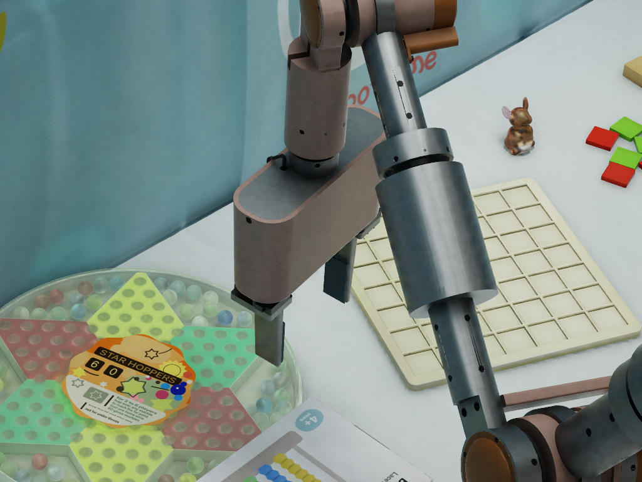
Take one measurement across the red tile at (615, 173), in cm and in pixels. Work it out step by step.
Real size ≈ 2.6 cm
Opposite edges: (605, 170), (631, 179)
Apparent size = √((631 − 605)² + (179 − 170)²) = 28 px
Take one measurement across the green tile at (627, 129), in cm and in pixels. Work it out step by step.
Real size ≈ 2.6 cm
Opposite edges: (615, 123), (639, 135)
Apparent size = √((639 − 615)² + (135 − 123)²) = 27 px
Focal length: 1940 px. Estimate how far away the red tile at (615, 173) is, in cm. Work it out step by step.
Depth = focal length × real size / apparent size = 1940 × 2.6 / 28 = 180.1 cm
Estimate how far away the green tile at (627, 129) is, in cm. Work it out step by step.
Depth = focal length × real size / apparent size = 1940 × 2.6 / 27 = 186.8 cm
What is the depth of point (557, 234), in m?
1.761
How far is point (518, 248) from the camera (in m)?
1.743
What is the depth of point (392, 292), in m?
1.688
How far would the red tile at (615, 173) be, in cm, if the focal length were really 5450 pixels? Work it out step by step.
Depth = focal length × real size / apparent size = 5450 × 2.6 / 28 = 506.1 cm
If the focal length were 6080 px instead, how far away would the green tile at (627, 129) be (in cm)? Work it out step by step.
Depth = focal length × real size / apparent size = 6080 × 2.6 / 27 = 585.5 cm
